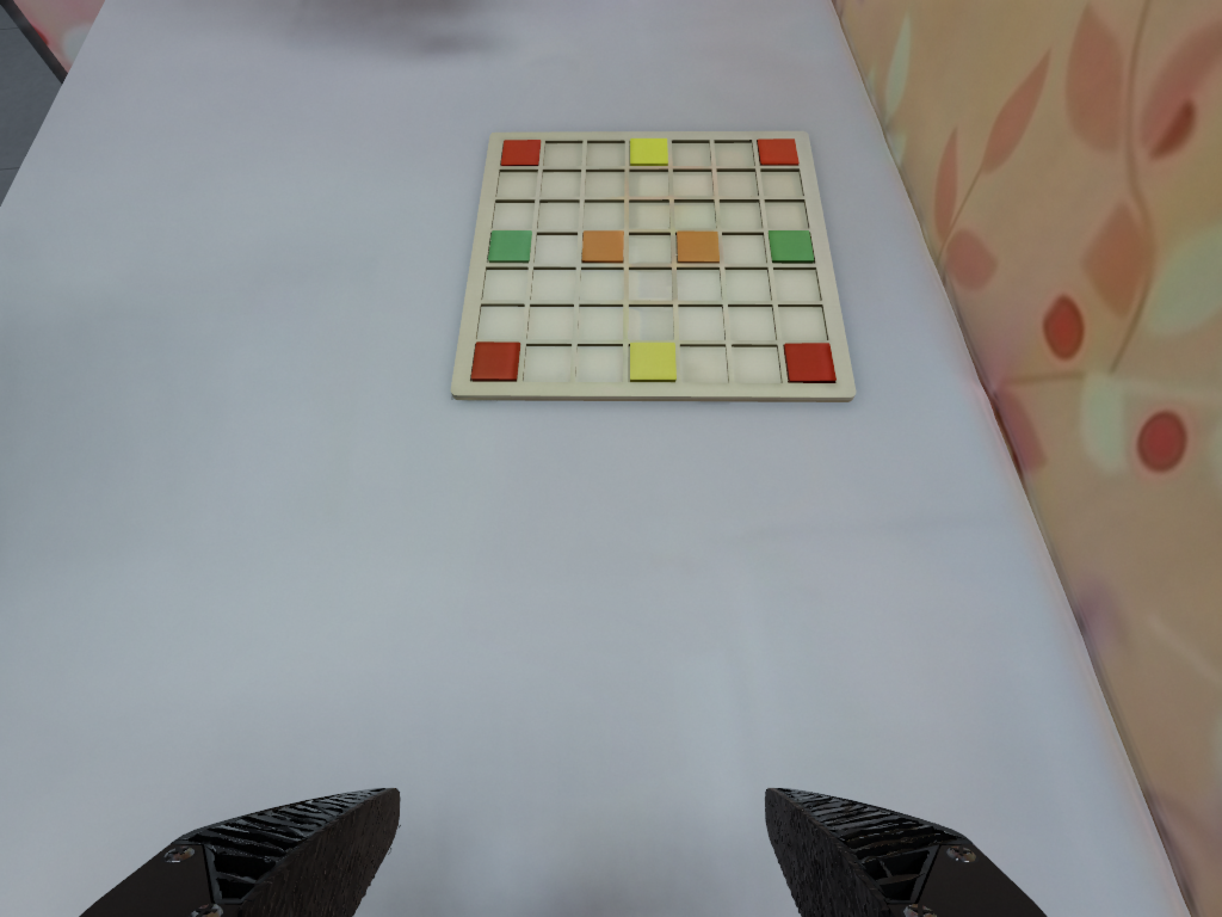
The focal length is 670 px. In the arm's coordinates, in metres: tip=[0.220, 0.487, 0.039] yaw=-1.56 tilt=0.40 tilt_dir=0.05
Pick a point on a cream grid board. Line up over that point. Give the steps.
Cream grid board: pixel (674, 302)
Where the gripper would land: (597, 790)
Error right in the image ≈ 0.042 m
Error up in the image ≈ 0.257 m
Image right, in the arm's axes = (cos(yaw), sin(yaw)) = (cos(-1.56), sin(-1.56)) = (0.011, -1.000)
Image up, in the arm's axes = (-sin(yaw), cos(yaw)) = (1.000, 0.011)
Move = error right · image right + error up · image up = 0.042 · (0.011, -1.000) + 0.257 · (1.000, 0.011) = (0.257, -0.039) m
Target = tip + move = (0.220, 0.487) + (0.257, -0.039) = (0.477, 0.448) m
Distance to move = √(0.257² + (-0.039)²) = 0.260 m
Lined up before moving (within 0.02 m)? 0.260 ≥ 0.02, so no
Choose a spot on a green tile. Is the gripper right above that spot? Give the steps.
Green tile: pixel (513, 240)
Where the gripper would land: (597, 790)
Error right in the image ≈ -0.056 m
Error up in the image ≈ 0.307 m
Image right, in the arm's axes = (cos(yaw), sin(yaw)) = (cos(-1.56), sin(-1.56)) = (0.011, -1.000)
Image up, in the arm's axes = (-sin(yaw), cos(yaw)) = (1.000, 0.011)
Move = error right · image right + error up · image up = -0.056 · (0.011, -1.000) + 0.307 · (1.000, 0.011) = (0.306, 0.059) m
Target = tip + move = (0.220, 0.487) + (0.306, 0.059) = (0.526, 0.546) m
Distance to move = √(0.306² + 0.059²) = 0.312 m
Lined up (within 0.02 m)? 0.312 ≥ 0.02, so no
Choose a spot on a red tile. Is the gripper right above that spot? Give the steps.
Red tile: pixel (797, 358)
Where the gripper would land: (597, 790)
Error right in the image ≈ 0.108 m
Error up in the image ≈ 0.215 m
Image right, in the arm's axes = (cos(yaw), sin(yaw)) = (cos(-1.56), sin(-1.56)) = (0.011, -1.000)
Image up, in the arm's axes = (-sin(yaw), cos(yaw)) = (1.000, 0.011)
Move = error right · image right + error up · image up = 0.108 · (0.011, -1.000) + 0.215 · (1.000, 0.011) = (0.216, -0.106) m
Target = tip + move = (0.220, 0.487) + (0.216, -0.106) = (0.436, 0.381) m
Distance to move = √(0.216² + (-0.106)²) = 0.241 m
Lined up (within 0.02 m)? 0.241 ≥ 0.02, so no
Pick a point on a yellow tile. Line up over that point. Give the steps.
Yellow tile: pixel (661, 363)
Where the gripper would land: (597, 790)
Error right in the image ≈ 0.033 m
Error up in the image ≈ 0.212 m
Image right, in the arm's axes = (cos(yaw), sin(yaw)) = (cos(-1.56), sin(-1.56)) = (0.011, -1.000)
Image up, in the arm's axes = (-sin(yaw), cos(yaw)) = (1.000, 0.011)
Move = error right · image right + error up · image up = 0.033 · (0.011, -1.000) + 0.212 · (1.000, 0.011) = (0.212, -0.031) m
Target = tip + move = (0.220, 0.487) + (0.212, -0.031) = (0.432, 0.456) m
Distance to move = √(0.212² + (-0.031)²) = 0.214 m
Lined up before moving (within 0.02 m)? 0.214 ≥ 0.02, so no
